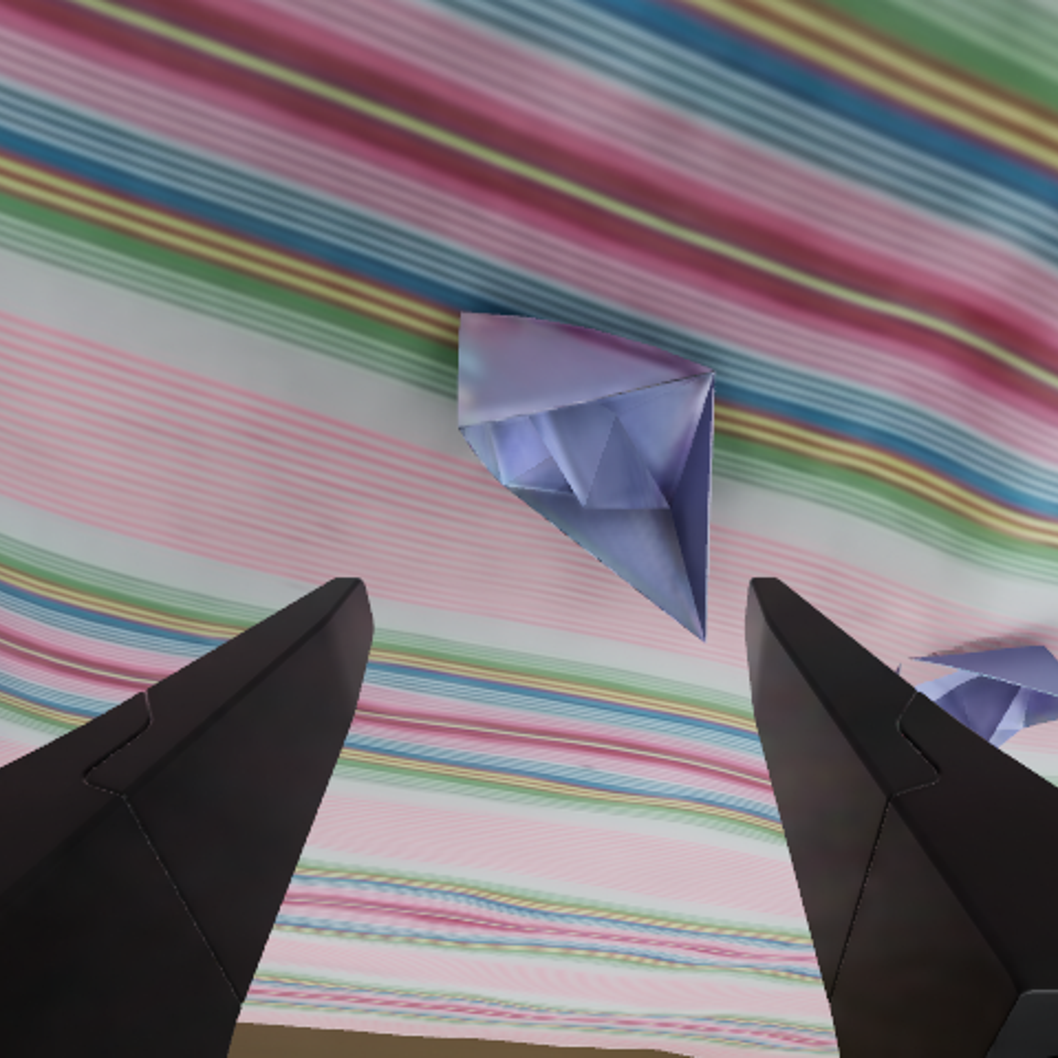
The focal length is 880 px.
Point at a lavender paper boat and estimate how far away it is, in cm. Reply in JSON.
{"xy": [642, 497], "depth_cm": 17.4}
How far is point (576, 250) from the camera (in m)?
0.143
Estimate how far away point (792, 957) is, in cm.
44.8
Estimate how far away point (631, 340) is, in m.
0.154
